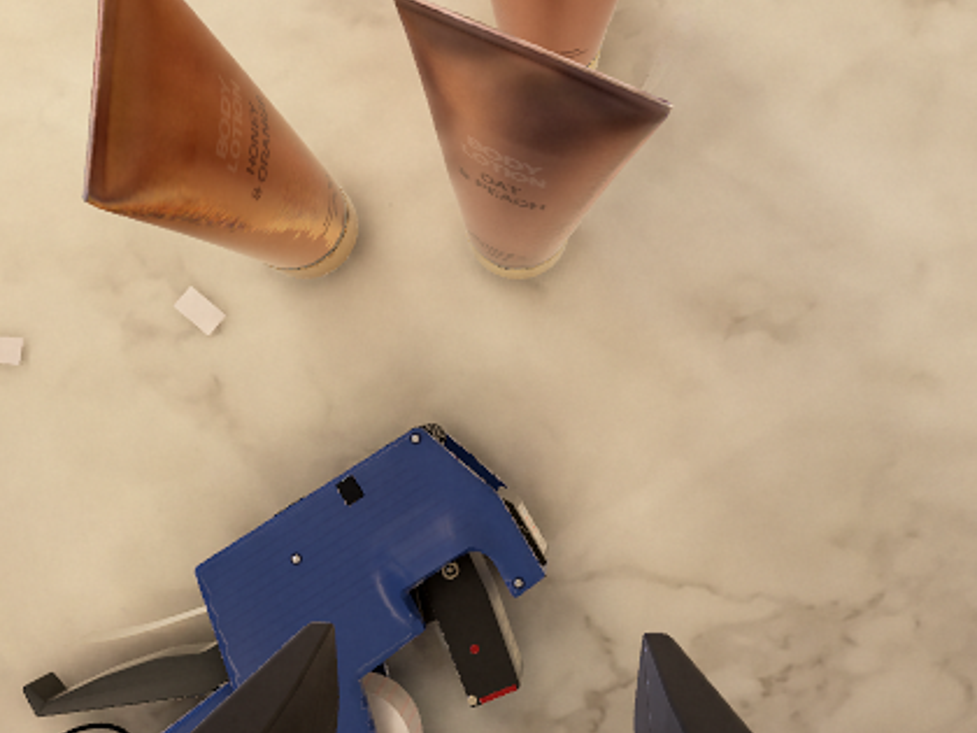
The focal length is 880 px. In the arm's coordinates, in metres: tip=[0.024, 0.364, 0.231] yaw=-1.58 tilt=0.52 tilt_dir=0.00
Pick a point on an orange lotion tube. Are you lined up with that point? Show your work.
Orange lotion tube: pixel (243, 187)
Going straight down, the gripper lands at: (509, 485)
Error right in the image ~ -0.086 m
Error up in the image ~ 0.098 m
Image right, in the arm's axes = (cos(yaw), sin(yaw)) = (cos(-1.58), sin(-1.58)) = (-0.009, -1.000)
Image up, in the arm's axes = (-sin(yaw), cos(yaw)) = (1.000, -0.009)
Move = error right * image right + error up * image up = -0.086 * (-0.009, -1.000) + 0.098 * (1.000, -0.009) = (0.099, 0.085) m
Goal = tip + move = (0.024, 0.364) + (0.099, 0.085) = (0.123, 0.449) m
Length of the move = sqrt(0.099**2 + 0.085**2) = 0.130 m
Lined up (within 0.02 m)? 0.130 >= 0.02, so no
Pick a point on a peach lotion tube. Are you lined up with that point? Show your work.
Peach lotion tube: pixel (503, 124)
Going straight down, the gripper lands at: (509, 485)
Error right in the image ~ -0.004 m
Error up in the image ~ 0.109 m
Image right, in the arm's axes = (cos(yaw), sin(yaw)) = (cos(-1.58), sin(-1.58)) = (-0.009, -1.000)
Image up, in the arm's axes = (-sin(yaw), cos(yaw)) = (1.000, -0.009)
Move = error right * image right + error up * image up = -0.004 * (-0.009, -1.000) + 0.109 * (1.000, -0.009) = (0.109, 0.003) m
Goal = tip + move = (0.024, 0.364) + (0.109, 0.003) = (0.133, 0.367) m
Length of the move = sqrt(0.109**2 + 0.003**2) = 0.109 m
Lined up (within 0.02 m)? 0.109 >= 0.02, so no
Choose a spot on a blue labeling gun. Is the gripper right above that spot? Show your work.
Blue labeling gun: pixel (419, 527)
Going straight down, the gripper lands at: (509, 485)
Error right in the image ~ -0.034 m
Error up in the image ~ -0.013 m
Image right, in the arm's axes = (cos(yaw), sin(yaw)) = (cos(-1.58), sin(-1.58)) = (-0.009, -1.000)
Image up, in the arm's axes = (-sin(yaw), cos(yaw)) = (1.000, -0.009)
Move = error right * image right + error up * image up = -0.034 * (-0.009, -1.000) + (-0.013) * (1.000, -0.009) = (-0.013, 0.034) m
Goal = tip + move = (0.024, 0.364) + (-0.013, 0.034) = (0.011, 0.398) m
Length of the move = sqrt((-0.013)**2 + 0.034**2) = 0.036 m
Lined up (within 0.02 m)? 0.036 >= 0.02, so no
